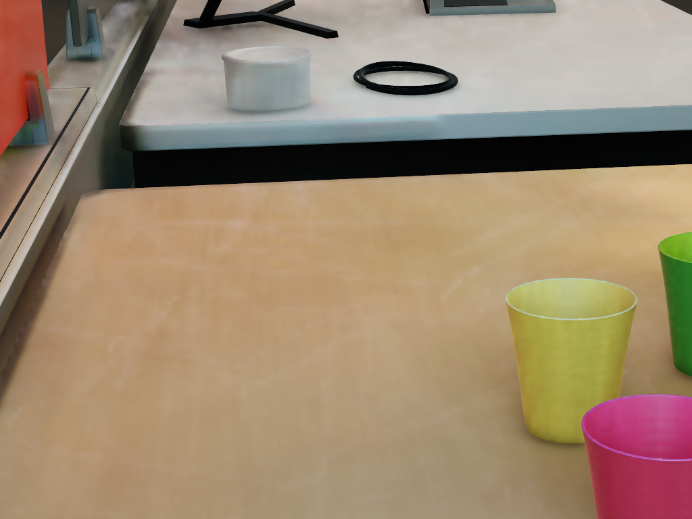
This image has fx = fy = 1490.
So which is further, pixel [142, 292] or pixel [652, 167]? Answer in a sentence.

Comparing pixel [652, 167] and pixel [142, 292], the more distant object is pixel [652, 167].

the camera and the yellow plastic cup at [583, 337] less than 2 meters apart? Return a boolean.

true

What is the distance between the yellow plastic cup at [583, 337] and the white tub at [249, 78], measured point to point, in m? No need to be exact. Answer in a sentence.

The real-world distance between the yellow plastic cup at [583, 337] and the white tub at [249, 78] is approximately 1.1 meters.

Taking depth into account, what's the distance between pixel [142, 292] and pixel [441, 209], in m? No need to be exact. Answer in a sentence.

In the real scene, pixel [142, 292] and pixel [441, 209] are separated by 0.3 meters, point to point.

Where along the depth axis is pixel [441, 209], counting from the camera, in m? No need to be exact. Answer in a sentence.

Pixel [441, 209] is at a depth of 1.4 meters.

From this vantage point, how far off is the white tub at [249, 78], in m? No need to be exact. Answer in a sentence.

The white tub at [249, 78] is at a depth of 1.9 meters.

Q: distance between pixel [333, 34] and pixel [378, 387], in m? No need to be exact. Answer in a sentence.

The distance from pixel [333, 34] to pixel [378, 387] is 1.5 meters.

